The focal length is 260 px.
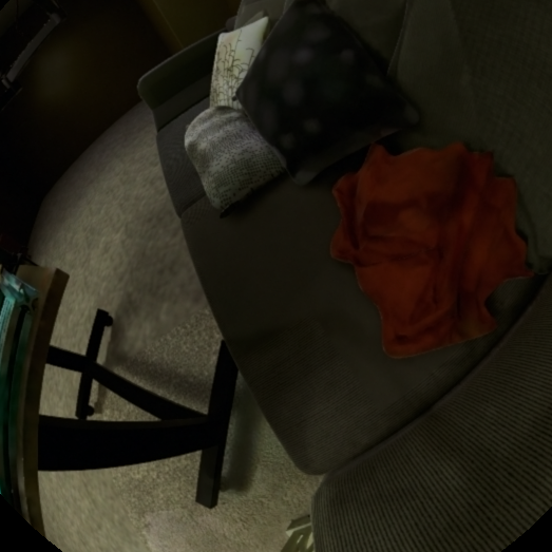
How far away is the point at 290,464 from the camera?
0.692 metres

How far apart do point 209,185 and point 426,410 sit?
0.739 metres

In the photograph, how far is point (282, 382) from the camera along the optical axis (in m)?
0.463

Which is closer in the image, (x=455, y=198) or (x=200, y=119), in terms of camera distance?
(x=455, y=198)

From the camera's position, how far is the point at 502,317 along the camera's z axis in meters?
0.354

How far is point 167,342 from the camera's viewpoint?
104.1 centimetres

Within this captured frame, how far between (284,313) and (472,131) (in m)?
0.486

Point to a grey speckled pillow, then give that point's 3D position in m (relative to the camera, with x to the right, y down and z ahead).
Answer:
(219, 152), at (-0.168, -0.354, 0.666)

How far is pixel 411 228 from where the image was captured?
37.0cm

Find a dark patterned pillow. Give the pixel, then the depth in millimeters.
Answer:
(282,90), 488 millimeters

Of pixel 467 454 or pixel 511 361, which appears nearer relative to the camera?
pixel 467 454

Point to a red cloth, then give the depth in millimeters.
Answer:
(434, 245), 355 millimeters

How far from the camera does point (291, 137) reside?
535mm

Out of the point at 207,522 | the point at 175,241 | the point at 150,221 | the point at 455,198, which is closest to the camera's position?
the point at 455,198

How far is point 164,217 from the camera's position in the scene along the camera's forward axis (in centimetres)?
140.8

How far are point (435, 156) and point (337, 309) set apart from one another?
0.331 metres

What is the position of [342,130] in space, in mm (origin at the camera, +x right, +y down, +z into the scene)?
(134, -290, 442)

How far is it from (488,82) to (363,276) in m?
0.403

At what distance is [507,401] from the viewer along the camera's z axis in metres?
0.177

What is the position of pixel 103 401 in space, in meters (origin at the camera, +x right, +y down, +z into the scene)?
(-0.902, 0.685, 1.031)
